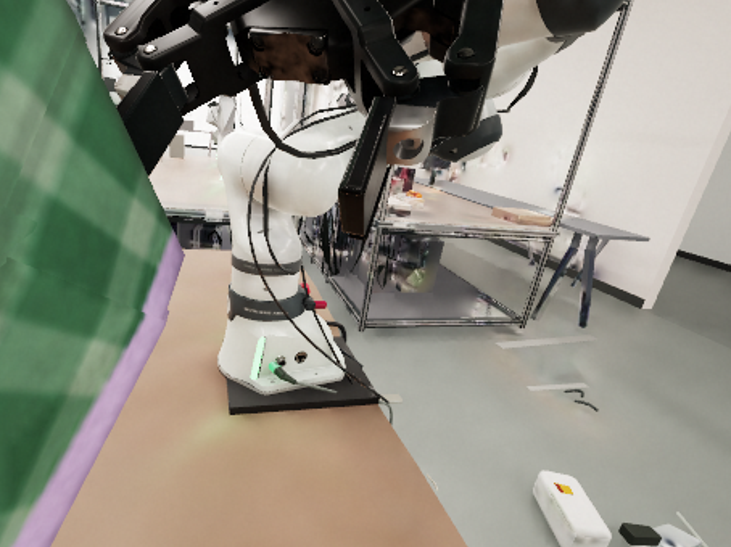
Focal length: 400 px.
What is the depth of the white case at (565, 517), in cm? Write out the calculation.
True span ≈ 15.4 cm
Endpoints: (550, 527), (590, 502)
Span in pixels = √((590 − 550)² + (527 − 502)²) = 47 px
Depth = focal length × true span / span in pixels = 400 × 15.4 / 47 = 131.1 cm
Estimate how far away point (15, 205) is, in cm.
7.6
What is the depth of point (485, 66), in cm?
11.7
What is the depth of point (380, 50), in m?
0.129
